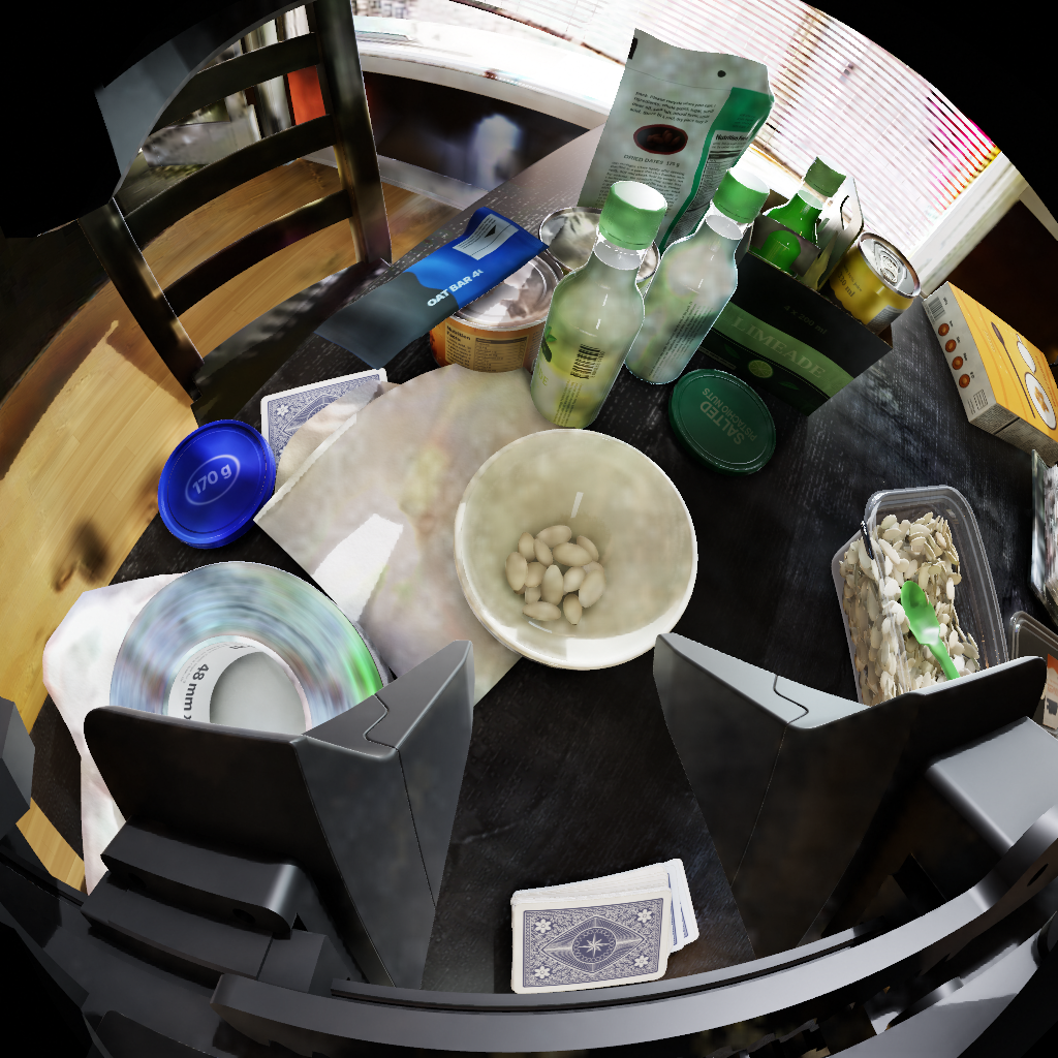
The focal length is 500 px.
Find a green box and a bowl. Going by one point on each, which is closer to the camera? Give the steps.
Green box: pixel (783, 360), depth ≈ 31.6 cm
Bowl: pixel (642, 507), depth ≈ 26.0 cm
Compare the depths: 26.0 < 31.6
Closer: bowl
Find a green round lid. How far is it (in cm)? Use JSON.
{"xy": [746, 442], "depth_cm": 32.7}
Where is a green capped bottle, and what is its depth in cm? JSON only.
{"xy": [582, 306], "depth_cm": 21.6}
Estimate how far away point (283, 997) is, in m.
0.02
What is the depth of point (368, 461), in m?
0.28
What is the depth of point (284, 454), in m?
0.28
